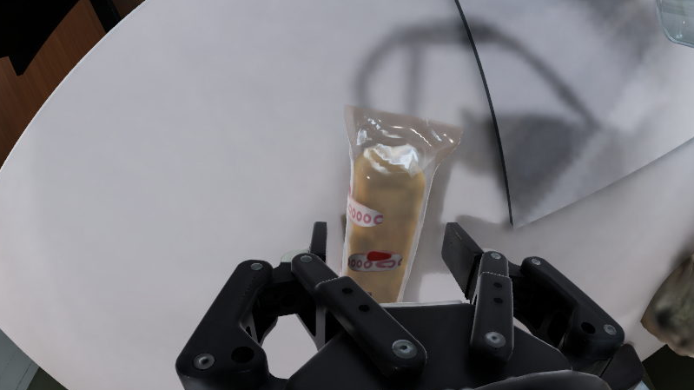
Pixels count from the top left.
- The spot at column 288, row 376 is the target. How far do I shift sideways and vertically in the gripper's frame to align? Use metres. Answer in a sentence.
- The alignment correction needed for the spot at column 288, row 376 in the gripper's own frame is 0.070 metres left and 0.181 metres down.
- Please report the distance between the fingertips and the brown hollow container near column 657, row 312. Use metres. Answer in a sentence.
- The separation between the fingertips and the brown hollow container near column 657, row 312 measures 0.422 metres.
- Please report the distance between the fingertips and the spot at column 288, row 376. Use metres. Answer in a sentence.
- The separation between the fingertips and the spot at column 288, row 376 measures 0.201 metres.
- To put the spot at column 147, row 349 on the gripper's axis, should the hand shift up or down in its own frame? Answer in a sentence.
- For pointing at the spot at column 147, row 349, the required vertical shift in the gripper frame is down.
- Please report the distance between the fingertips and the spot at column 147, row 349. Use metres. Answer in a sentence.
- The separation between the fingertips and the spot at column 147, row 349 measures 0.282 metres.
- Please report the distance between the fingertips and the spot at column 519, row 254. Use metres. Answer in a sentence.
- The separation between the fingertips and the spot at column 519, row 254 measures 0.114 metres.
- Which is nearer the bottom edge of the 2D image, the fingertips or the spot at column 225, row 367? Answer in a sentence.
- The spot at column 225, row 367 is nearer the bottom of the 2D image than the fingertips.
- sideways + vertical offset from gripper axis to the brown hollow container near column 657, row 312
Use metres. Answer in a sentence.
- In the gripper's frame, pointing the fingers straight at the brown hollow container near column 657, row 312 calls for a shift of 0.404 metres right and 0.121 metres down.
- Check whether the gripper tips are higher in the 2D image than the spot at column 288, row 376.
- Yes.
